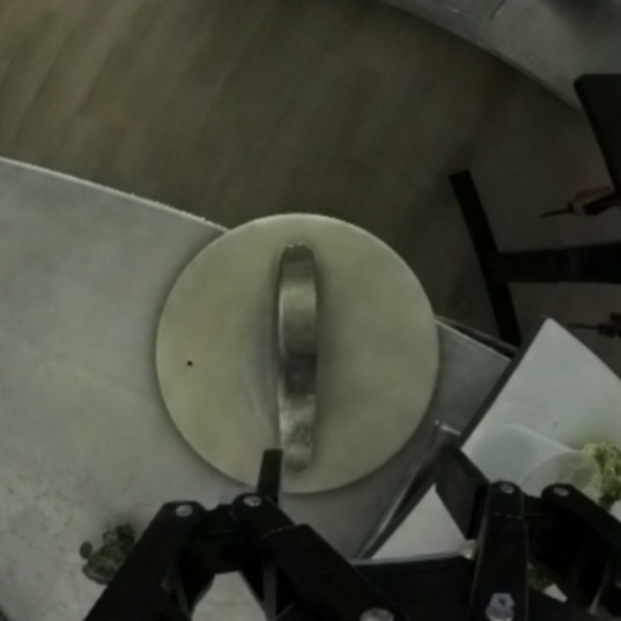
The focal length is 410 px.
Guess how far the round pot lid at (330, 356) is from the lens. (in cm)
Answer: 28.0 cm
Given 20 cm, is pixel (329, 568) nearer the camera than that? True or false?
Answer: true
Kindly provide the distance between the round pot lid at (330, 356) and pixel (576, 496). (in cm)
Answer: 19.4 cm
What distance is pixel (309, 615) from the camera at? (in cm)
Answer: 6.7 cm
Need depth of pixel (191, 210) from the camera. (in cm)
Answer: 119.9 cm
